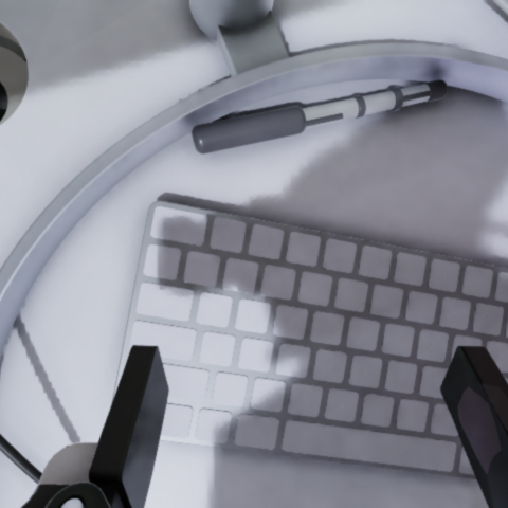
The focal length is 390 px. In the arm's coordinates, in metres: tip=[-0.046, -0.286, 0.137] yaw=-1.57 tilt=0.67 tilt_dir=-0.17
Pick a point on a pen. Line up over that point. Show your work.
Pen: at (279, 119)
Spot straight below the gripper: (274, 317)
Offset right in the picture ≈ 0.002 m
Offset up in the picture ≈ 0.098 m
Picture right, in the arm's axes = (cos(yaw), sin(yaw)) = (cos(-1.57), sin(-1.57)) = (0.001, -1.000)
Picture up, in the arm's axes = (-sin(yaw), cos(yaw)) = (1.000, 0.001)
Move = offset right × picture right + offset up × picture up = 0.002 × (0.001, -1.000) + 0.098 × (1.000, 0.001) = (0.098, -0.002) m
Goal = tip + move = (-0.046, -0.286) + (0.098, -0.002) = (0.052, -0.288) m
Distance to move = √(0.098² + (-0.002)²) = 0.098 m
Already lined up (within 0.02 m)? 0.098 ≥ 0.02, so no
